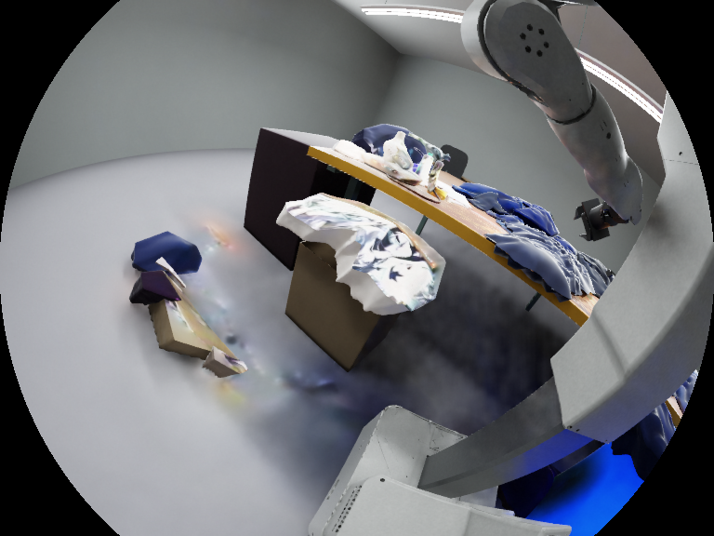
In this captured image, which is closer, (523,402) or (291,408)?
(523,402)

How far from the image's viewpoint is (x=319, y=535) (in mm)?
327

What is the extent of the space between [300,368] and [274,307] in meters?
0.36

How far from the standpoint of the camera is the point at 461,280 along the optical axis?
215.1 centimetres

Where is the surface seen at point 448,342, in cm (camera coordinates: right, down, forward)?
(56.0, 45.8, 139.1)

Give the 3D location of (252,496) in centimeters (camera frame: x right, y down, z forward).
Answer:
(-32.4, 70.8, 48.0)

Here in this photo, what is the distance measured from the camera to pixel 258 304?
1161 mm

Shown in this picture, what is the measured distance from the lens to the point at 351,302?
881 mm

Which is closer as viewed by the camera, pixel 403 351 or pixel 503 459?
pixel 503 459

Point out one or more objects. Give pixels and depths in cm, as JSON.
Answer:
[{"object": "blue jacket", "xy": [471, 188], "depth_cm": 120.8}, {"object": "navy jacket", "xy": [535, 252], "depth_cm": 58.8}]

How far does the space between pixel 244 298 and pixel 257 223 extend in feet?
1.97

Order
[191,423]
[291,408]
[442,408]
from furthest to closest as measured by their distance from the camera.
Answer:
[442,408]
[291,408]
[191,423]

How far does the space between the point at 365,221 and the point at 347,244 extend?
3.97 inches

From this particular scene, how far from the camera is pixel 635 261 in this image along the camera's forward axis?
19.3 centimetres

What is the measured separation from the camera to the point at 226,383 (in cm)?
77.5

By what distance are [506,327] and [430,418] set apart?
124.3 cm

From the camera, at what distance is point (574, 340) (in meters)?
0.29

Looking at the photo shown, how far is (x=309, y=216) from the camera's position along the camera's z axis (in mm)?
809
